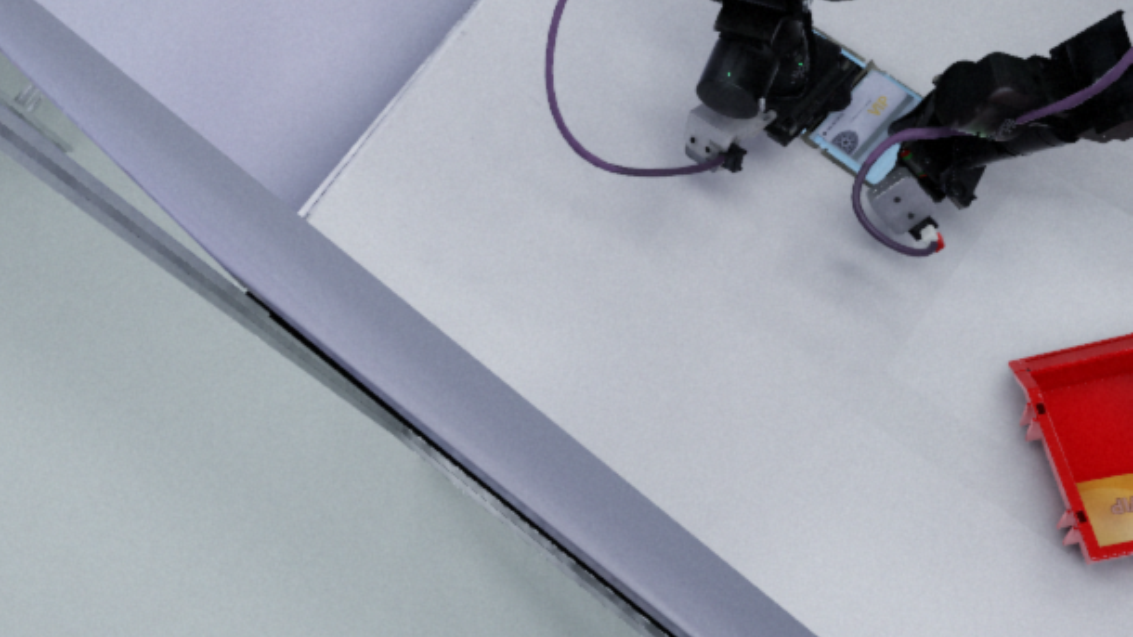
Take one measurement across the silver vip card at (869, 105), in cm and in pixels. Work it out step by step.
Actual size ≈ 8.5 cm
Opposite edges: (834, 144), (892, 81)
Apparent size = √((892 - 834)² + (144 - 81)²) = 86 px
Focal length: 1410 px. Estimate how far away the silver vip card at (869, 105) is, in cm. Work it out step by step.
Depth = focal length · actual size / apparent size = 1410 · 8.5 / 86 = 139.4 cm
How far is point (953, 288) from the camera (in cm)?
129.0
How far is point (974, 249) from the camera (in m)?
1.299
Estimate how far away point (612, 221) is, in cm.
141.3
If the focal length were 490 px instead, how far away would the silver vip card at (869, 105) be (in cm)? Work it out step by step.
Depth = focal length · actual size / apparent size = 490 · 8.5 / 86 = 48.4 cm
